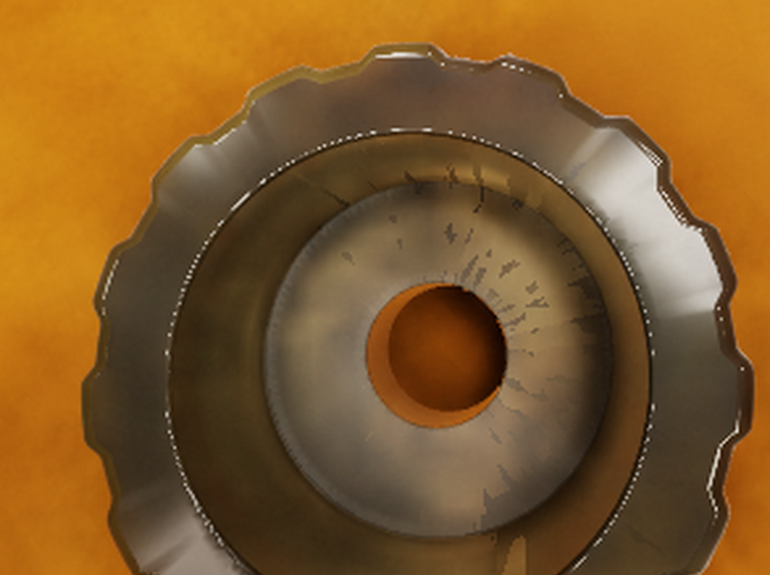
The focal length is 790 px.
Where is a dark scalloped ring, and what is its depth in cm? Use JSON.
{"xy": [314, 487], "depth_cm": 8.3}
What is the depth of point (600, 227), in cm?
6.6
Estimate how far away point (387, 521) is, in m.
0.083
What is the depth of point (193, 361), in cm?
7.1
